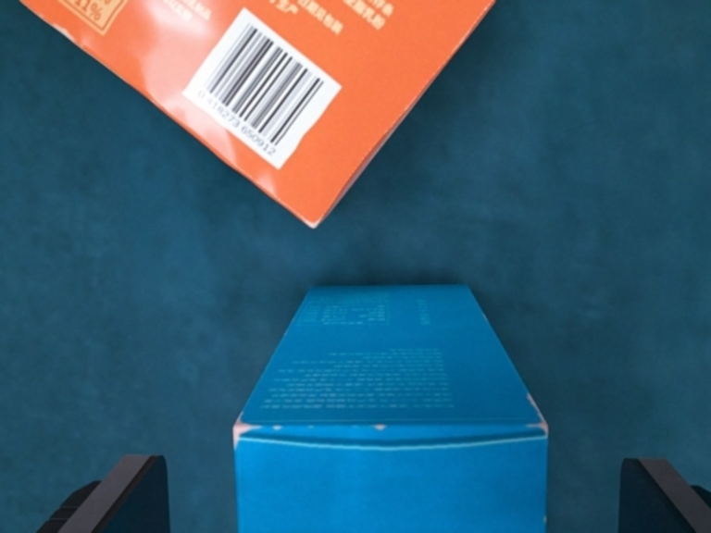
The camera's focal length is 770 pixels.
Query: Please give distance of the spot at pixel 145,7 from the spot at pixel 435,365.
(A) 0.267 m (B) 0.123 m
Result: (B) 0.123 m
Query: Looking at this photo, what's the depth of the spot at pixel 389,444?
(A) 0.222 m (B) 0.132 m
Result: (B) 0.132 m
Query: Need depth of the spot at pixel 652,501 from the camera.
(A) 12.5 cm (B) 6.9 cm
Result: (A) 12.5 cm
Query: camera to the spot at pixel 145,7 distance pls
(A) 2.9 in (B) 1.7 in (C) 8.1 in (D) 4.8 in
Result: (C) 8.1 in
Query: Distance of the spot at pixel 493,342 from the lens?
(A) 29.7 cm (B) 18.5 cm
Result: (B) 18.5 cm
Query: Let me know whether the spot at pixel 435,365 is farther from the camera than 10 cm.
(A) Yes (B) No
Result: (A) Yes
